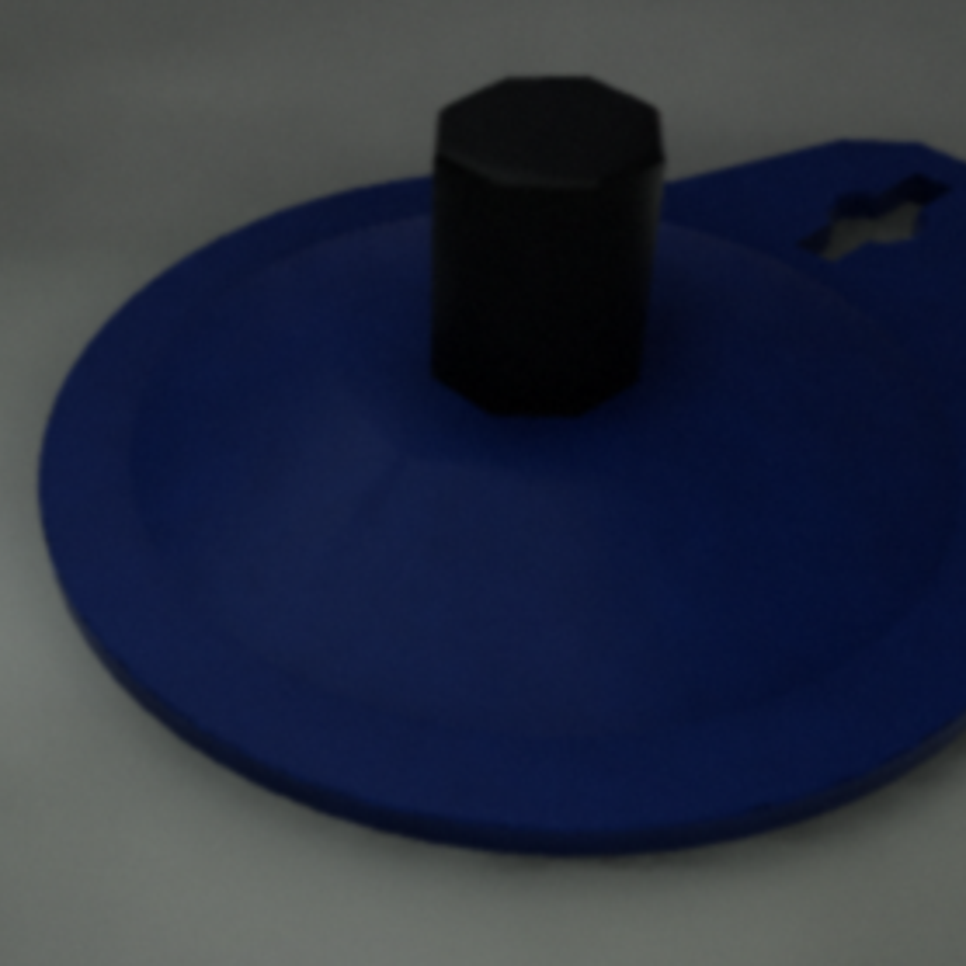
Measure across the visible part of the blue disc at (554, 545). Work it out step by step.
Actual size: about 6.9 cm
Edges: (554, 77), (554, 857)
Apparent size = 857 - 77 = 780 px
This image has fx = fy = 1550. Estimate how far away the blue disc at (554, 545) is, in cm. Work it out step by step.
Distance = focal length * actual size / apparent size = 1550 * 6.9 / 780 = 13.7 cm
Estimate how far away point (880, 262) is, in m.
0.18
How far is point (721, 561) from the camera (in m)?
0.14
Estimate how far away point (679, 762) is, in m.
0.13
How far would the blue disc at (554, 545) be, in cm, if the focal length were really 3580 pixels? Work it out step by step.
Distance = focal length * actual size / apparent size = 3580 * 6.9 / 780 = 31.7 cm
